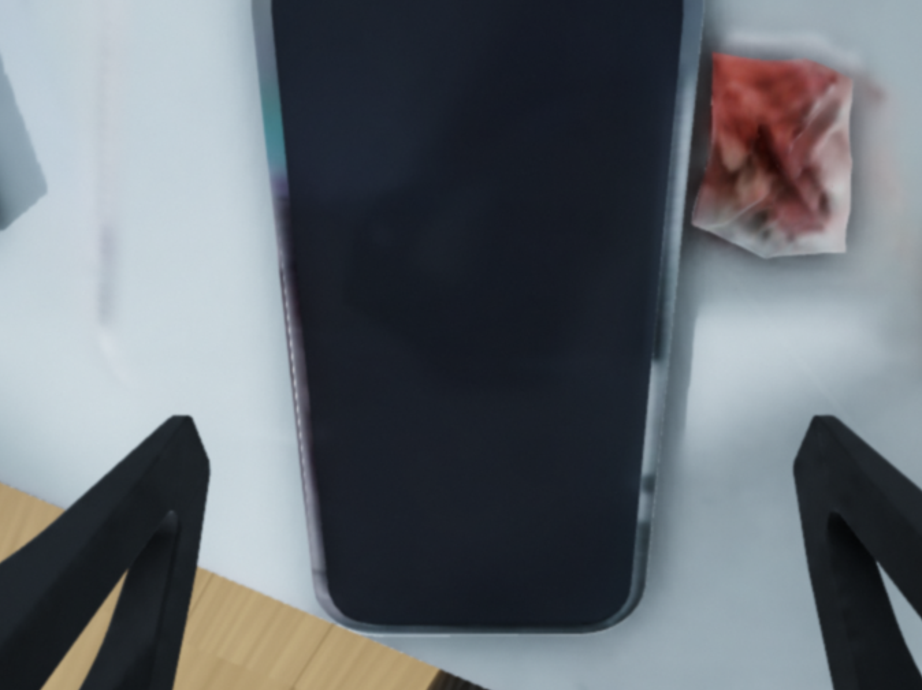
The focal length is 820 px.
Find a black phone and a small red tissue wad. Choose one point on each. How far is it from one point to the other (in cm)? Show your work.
Black phone: pixel (519, 416), depth ≈ 17.0 cm
Small red tissue wad: pixel (798, 201), depth ≈ 15.2 cm
Gap in the image plane ≈ 6.6 cm
Depth gap = 17.0 − 15.2 = 1.8 cm
Straight-line distance = √(gap in the image plane² + depth gap²) = √(6.6² + 1.8²) = 6.8 cm
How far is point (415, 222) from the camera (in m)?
0.153
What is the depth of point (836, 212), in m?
0.153
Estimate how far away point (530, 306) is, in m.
0.160
